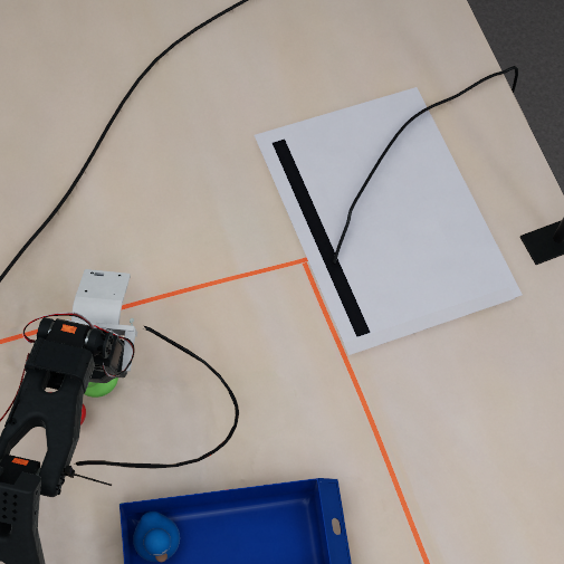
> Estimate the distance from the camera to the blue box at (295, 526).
About 1.08m
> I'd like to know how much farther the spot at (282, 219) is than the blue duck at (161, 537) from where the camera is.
About 0.21m
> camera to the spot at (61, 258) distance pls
About 1.21m
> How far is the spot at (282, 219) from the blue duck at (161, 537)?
About 0.40m
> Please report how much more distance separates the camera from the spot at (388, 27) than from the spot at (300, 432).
About 0.24m
